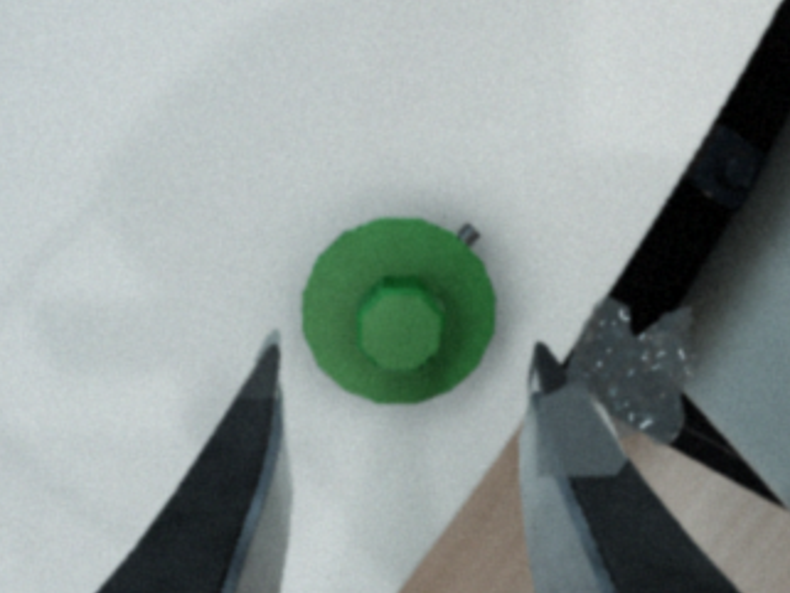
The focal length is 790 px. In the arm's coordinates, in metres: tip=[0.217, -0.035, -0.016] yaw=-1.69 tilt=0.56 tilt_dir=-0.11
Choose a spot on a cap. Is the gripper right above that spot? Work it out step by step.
Cap: pixel (390, 306)
Going straight down, the gripper lands at: (402, 327)
Gap right in the picture ≈ -0.002 m
Gap up in the picture ≈ 0.004 m
Picture right, in the arm's axes = (cos(yaw), sin(yaw)) = (cos(-1.69), sin(-1.69)) = (-0.119, -0.993)
Picture up, in the arm's axes = (-sin(yaw), cos(yaw)) = (0.993, -0.119)
Move = gap right × picture right + gap up × picture up = -0.002 × (-0.119, -0.993) + 0.004 × (0.993, -0.119) = (0.004, 0.002) m
New position = tip + move = (0.217, -0.035) + (0.004, 0.002) = (0.221, -0.033) m
Distance to move = √(0.004² + 0.002²) = 0.004 m
Lined up (within 0.02 m)? 0.004 < 0.02, so yes
